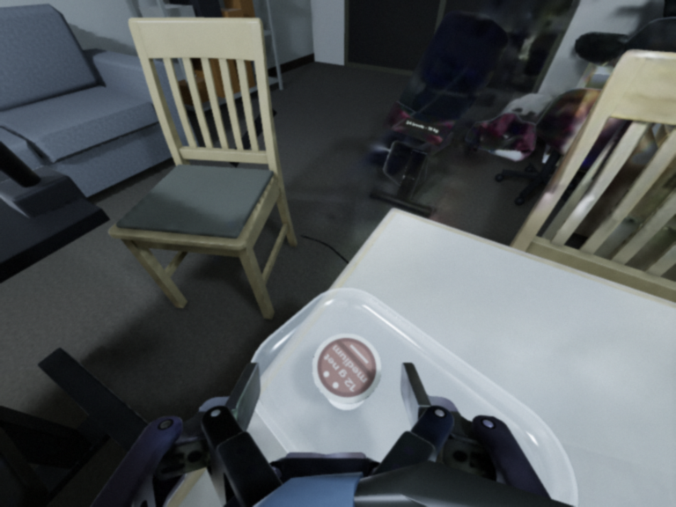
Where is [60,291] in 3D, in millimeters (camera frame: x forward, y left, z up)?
(1239, 1249, -172)

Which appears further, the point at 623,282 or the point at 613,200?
the point at 613,200

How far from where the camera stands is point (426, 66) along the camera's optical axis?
52.27 inches

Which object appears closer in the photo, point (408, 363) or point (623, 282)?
point (408, 363)

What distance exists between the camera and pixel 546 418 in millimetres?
217

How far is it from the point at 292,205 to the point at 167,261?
0.719 metres

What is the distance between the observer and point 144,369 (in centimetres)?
99.7

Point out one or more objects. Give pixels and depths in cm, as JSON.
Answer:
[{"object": "wooden chair", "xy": [647, 103], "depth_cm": 48.3}, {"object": "white cup", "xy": [358, 377], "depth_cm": 19.4}, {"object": "office chair", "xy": [559, 121], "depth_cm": 137.2}]

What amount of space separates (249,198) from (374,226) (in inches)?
30.66

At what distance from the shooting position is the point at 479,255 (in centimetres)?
33.6

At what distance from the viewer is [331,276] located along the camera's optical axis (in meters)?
1.278

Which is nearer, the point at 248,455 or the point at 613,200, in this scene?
the point at 248,455

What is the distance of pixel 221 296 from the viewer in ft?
3.975

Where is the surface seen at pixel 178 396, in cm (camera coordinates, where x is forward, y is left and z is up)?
(93.3, 54.1, -48.4)

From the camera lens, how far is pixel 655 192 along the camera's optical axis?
0.593m

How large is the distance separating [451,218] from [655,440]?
1.443 m

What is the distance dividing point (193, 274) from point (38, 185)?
91.5cm

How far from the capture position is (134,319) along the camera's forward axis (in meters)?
1.139
